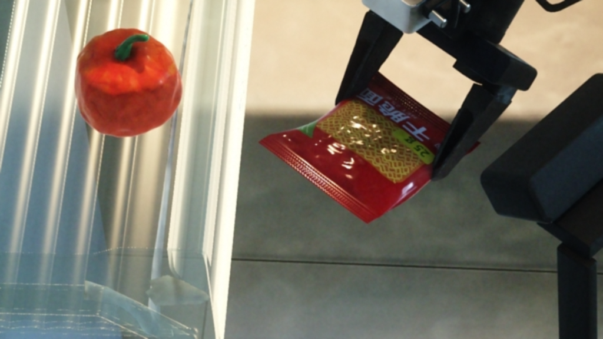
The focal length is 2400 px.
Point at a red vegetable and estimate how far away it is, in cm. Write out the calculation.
Position in the image: (115, 98)
Edges: (109, 30), (143, 133)
Apparent size = sqrt((143 - 109)^2 + (133 - 30)^2) = 108 px
Physical size: about 7.8 cm
Distance = focal length * physical size / apparent size = 2400 * 7.8 / 108 = 173.3 cm
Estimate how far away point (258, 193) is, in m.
2.745
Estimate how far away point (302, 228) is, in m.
2.713
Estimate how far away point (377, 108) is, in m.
1.534
